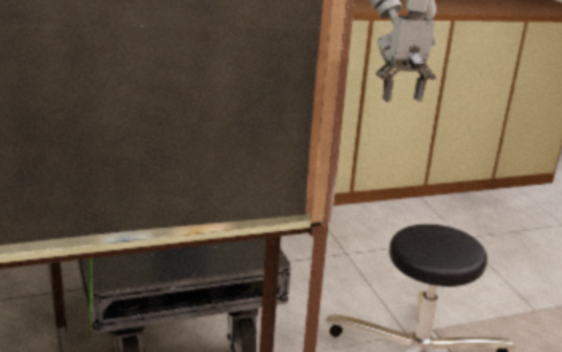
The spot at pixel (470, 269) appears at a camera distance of seven feet.
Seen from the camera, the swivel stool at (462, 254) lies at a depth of seven feet.
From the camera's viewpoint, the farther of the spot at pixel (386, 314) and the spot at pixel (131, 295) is the spot at pixel (386, 314).
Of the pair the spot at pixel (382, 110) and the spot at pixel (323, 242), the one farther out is the spot at pixel (382, 110).
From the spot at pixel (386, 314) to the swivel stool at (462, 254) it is two feet.
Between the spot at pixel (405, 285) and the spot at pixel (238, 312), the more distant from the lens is the spot at pixel (405, 285).
